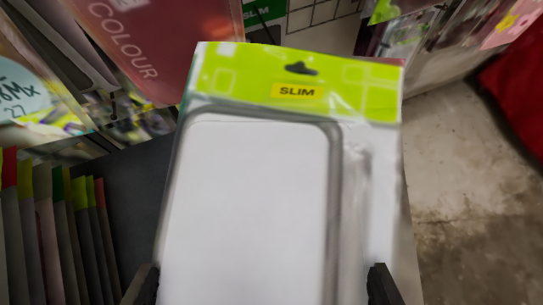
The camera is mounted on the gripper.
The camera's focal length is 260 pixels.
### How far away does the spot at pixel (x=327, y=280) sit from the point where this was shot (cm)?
11.1cm

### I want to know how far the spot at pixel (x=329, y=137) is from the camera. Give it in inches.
5.1in

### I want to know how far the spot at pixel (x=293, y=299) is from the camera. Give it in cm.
10.9cm

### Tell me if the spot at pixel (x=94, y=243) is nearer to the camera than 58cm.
Yes

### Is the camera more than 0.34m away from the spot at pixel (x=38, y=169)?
No

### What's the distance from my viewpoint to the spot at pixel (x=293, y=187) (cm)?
12.2cm

